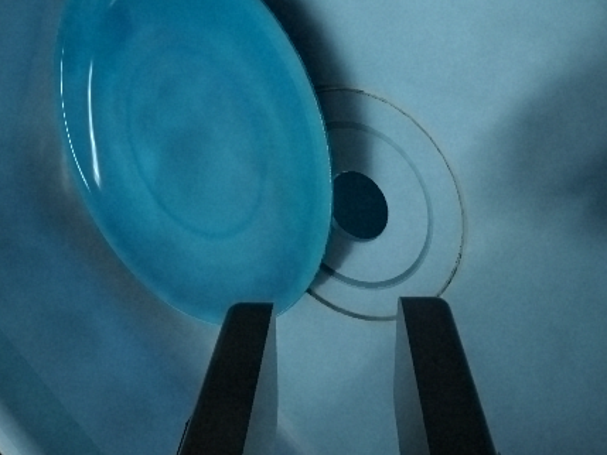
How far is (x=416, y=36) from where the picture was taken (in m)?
0.12

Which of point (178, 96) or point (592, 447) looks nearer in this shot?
point (592, 447)

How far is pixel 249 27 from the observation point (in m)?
0.14

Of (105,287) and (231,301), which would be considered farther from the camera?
(105,287)

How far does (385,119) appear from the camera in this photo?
0.454 ft

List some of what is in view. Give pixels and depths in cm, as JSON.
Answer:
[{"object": "blue plate", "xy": [194, 194], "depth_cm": 17.4}]

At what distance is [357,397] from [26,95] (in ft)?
0.42

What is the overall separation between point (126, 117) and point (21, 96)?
33 mm

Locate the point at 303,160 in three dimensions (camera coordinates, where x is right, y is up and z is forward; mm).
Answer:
(0, 15, 145)

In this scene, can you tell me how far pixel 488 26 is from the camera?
11.6 centimetres

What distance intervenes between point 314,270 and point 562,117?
0.06 metres

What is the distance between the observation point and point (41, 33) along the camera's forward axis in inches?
6.88

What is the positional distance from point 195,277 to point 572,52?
11.9 centimetres

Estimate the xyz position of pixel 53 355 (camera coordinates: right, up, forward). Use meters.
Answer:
(-0.071, -0.036, 0.183)

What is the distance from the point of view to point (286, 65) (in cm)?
13.4

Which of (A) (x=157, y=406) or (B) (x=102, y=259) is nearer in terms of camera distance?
(A) (x=157, y=406)

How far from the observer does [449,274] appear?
14.2cm

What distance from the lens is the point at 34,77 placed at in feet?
0.61
